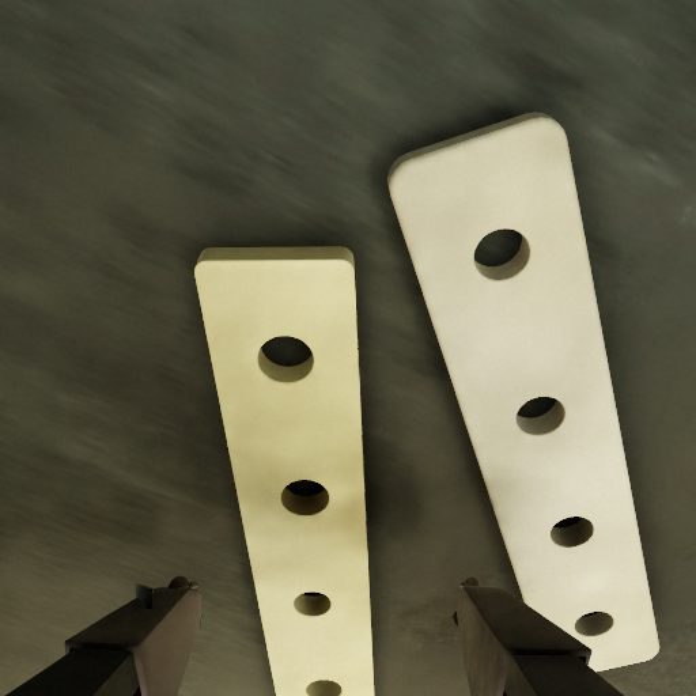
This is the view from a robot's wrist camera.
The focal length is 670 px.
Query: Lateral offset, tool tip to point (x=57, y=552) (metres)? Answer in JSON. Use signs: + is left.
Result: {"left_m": 0.067}
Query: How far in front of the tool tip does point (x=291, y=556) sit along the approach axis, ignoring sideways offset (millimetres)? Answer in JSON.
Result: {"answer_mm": 10}
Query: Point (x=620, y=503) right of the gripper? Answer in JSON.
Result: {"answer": true}
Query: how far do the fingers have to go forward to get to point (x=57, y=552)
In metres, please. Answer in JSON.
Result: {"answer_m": 0.018}
